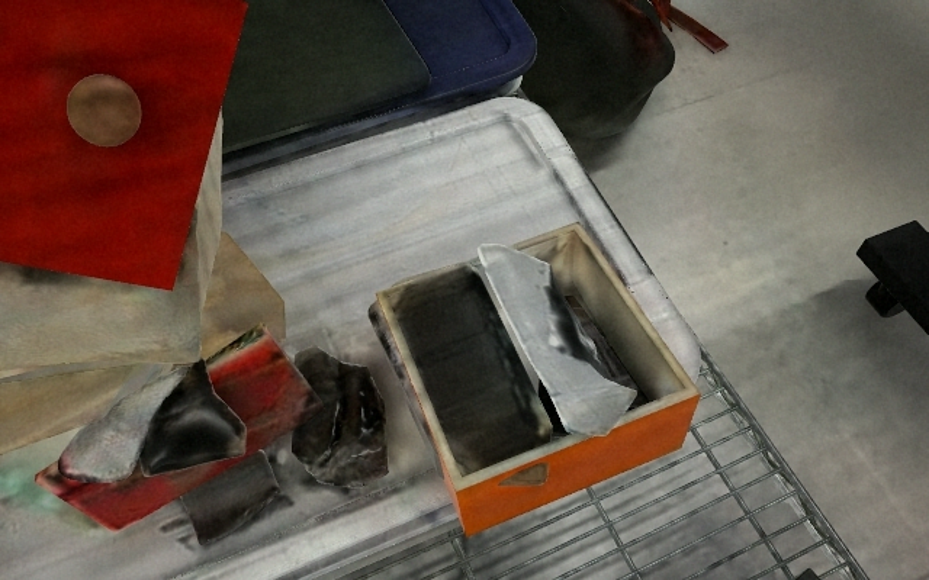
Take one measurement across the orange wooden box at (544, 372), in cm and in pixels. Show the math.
Actual size ≈ 14.3 cm
Edge pixels: (491, 243), (591, 485)
Size in pixels = √((591 − 491)² + (485 − 243)²) = 262 px
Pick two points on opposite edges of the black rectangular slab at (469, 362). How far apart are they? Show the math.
Actual size ≈ 5.3 cm
Edge pixels: (422, 382), (513, 345)
Size in pixels = √((513 − 422)² + (382 − 345)²) = 98 px
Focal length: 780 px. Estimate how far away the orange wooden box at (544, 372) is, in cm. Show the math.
Depth = focal length × actual size / size in pixels = 780 × 14.3 / 262 = 42.6 cm
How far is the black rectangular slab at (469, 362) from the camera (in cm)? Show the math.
Depth = focal length × actual size / size in pixels = 780 × 5.3 / 98 = 42.2 cm
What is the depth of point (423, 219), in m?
0.541
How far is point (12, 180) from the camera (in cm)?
25.5
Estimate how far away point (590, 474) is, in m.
0.414
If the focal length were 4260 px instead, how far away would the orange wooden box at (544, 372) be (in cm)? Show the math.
Depth = focal length × actual size / size in pixels = 4260 × 14.3 / 262 = 232.5 cm
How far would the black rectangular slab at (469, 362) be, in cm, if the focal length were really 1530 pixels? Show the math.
Depth = focal length × actual size / size in pixels = 1530 × 5.3 / 98 = 82.7 cm
